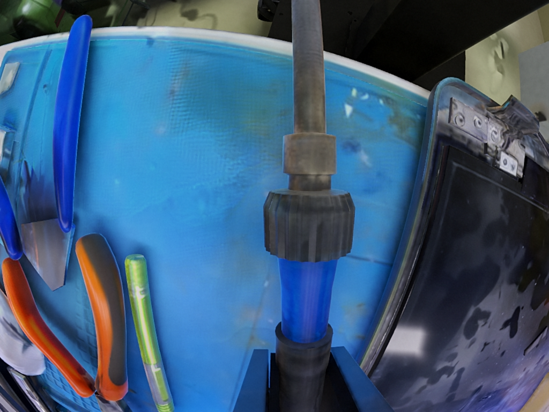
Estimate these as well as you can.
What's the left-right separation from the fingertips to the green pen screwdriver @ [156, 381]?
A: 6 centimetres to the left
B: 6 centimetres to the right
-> A
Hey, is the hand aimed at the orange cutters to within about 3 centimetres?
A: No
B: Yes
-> A
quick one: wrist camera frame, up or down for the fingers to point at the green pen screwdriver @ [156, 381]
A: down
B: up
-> A
